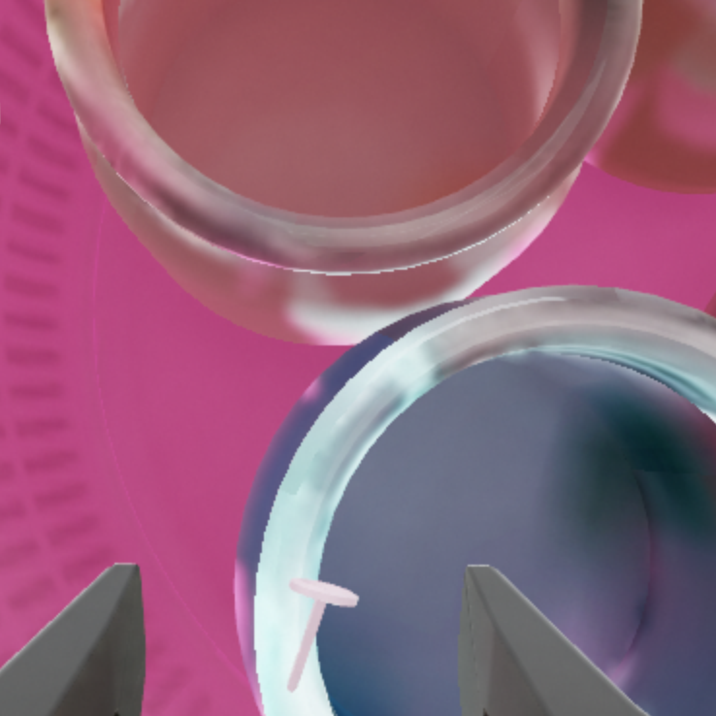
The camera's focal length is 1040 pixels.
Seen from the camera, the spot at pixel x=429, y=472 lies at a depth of 213 millimetres.
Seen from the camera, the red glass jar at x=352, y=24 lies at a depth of 219 millimetres.
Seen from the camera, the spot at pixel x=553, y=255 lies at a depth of 227 millimetres.
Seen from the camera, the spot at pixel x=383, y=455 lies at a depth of 212 millimetres.
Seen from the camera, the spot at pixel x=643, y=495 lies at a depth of 213 millimetres.
